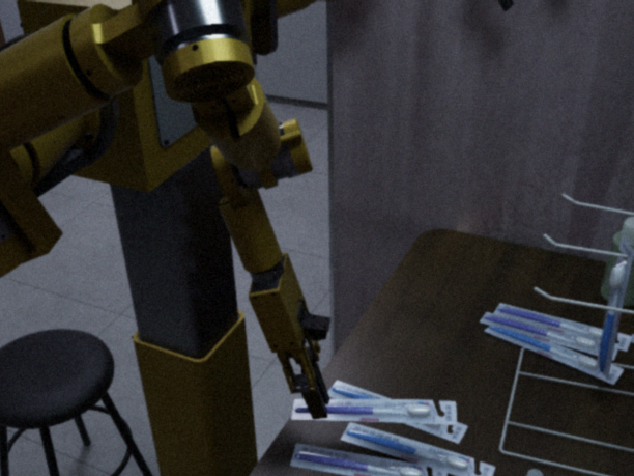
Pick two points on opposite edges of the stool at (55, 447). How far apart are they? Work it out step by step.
Physical span ≈ 33.7 cm
Edges: (0, 467), (126, 422)
Span in pixels = √((126 - 0)² + (467 - 422)²) = 134 px
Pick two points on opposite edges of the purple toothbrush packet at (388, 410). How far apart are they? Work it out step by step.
Physical span ≈ 22.4 cm
Edges: (293, 407), (456, 413)
Span in pixels = √((456 - 293)² + (413 - 407)²) = 163 px
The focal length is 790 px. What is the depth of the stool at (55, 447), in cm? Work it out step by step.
Depth = focal length · physical span / span in pixels = 790 · 33.7 / 134 = 198.7 cm
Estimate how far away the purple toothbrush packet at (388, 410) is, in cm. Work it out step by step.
Depth = focal length · physical span / span in pixels = 790 · 22.4 / 163 = 108.6 cm
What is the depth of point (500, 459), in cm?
116.3
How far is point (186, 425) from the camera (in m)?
1.505
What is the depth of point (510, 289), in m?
1.490
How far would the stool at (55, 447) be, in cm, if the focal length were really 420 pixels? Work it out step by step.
Depth = focal length · physical span / span in pixels = 420 · 33.7 / 134 = 105.6 cm
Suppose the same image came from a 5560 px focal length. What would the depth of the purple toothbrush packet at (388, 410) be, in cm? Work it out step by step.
Depth = focal length · physical span / span in pixels = 5560 · 22.4 / 163 = 764.1 cm
